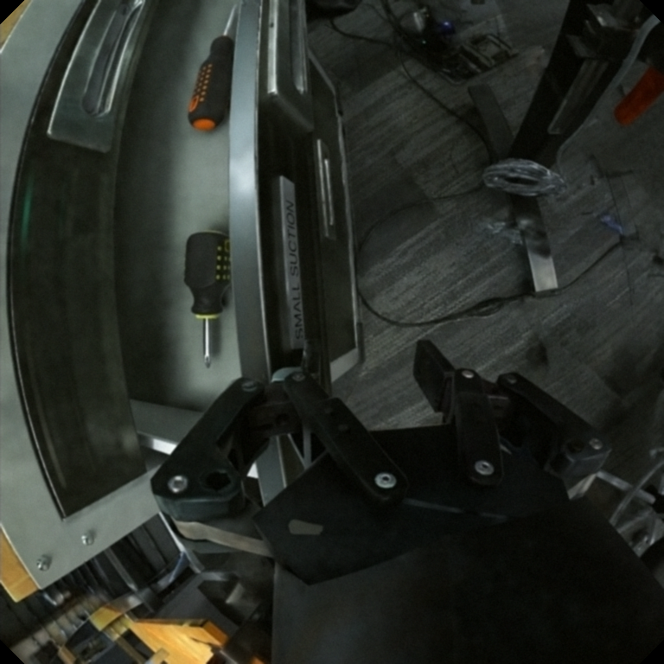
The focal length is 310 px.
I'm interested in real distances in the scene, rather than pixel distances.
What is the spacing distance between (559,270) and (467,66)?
0.676 meters

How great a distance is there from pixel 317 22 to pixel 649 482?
2.106 metres

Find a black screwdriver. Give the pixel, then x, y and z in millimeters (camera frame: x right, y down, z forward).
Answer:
(214, 74), at (-95, -210, 180)

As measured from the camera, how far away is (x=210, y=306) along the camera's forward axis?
0.205 metres

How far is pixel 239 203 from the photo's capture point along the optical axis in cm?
13.0

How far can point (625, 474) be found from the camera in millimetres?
626

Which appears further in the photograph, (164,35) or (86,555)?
(164,35)

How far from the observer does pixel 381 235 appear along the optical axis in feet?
2.738

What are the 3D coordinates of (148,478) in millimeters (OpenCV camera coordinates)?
(-129, 103, 176)

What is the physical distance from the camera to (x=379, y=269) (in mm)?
849

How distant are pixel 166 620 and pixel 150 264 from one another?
593 mm

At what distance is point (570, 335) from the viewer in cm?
68.4

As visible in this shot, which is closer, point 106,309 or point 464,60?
point 106,309

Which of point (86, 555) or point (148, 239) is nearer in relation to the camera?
point (86, 555)

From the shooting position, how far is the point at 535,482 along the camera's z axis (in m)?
0.066

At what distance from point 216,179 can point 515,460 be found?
0.259 m

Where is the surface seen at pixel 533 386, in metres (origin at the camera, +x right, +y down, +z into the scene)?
(0.081, 0.022, 0.106)

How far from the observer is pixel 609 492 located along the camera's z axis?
2.132ft
